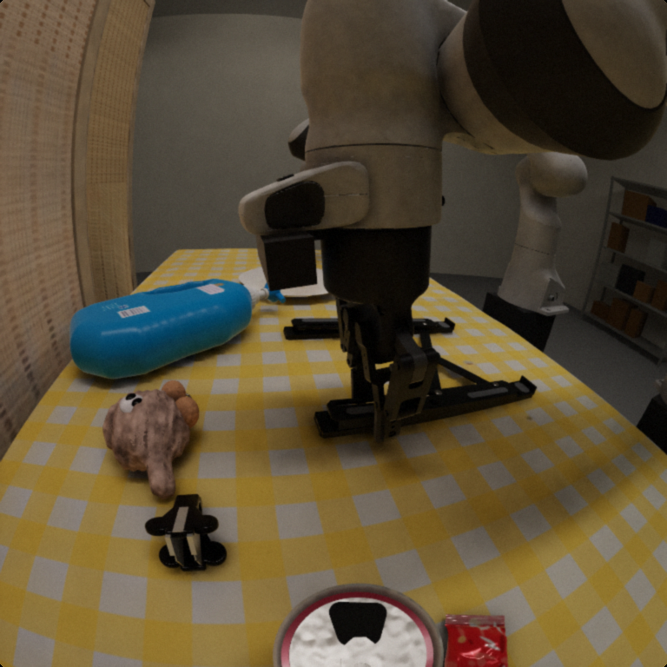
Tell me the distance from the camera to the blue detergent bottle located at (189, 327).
Roughly 329 millimeters
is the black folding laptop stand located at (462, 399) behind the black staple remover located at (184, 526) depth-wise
Yes
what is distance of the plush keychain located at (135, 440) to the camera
Roughly 182 millimeters
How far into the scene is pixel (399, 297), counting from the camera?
Roughly 193 millimeters
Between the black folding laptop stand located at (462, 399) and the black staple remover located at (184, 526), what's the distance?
Roughly 269 millimeters
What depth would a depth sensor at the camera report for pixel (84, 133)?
Roughly 298 millimeters
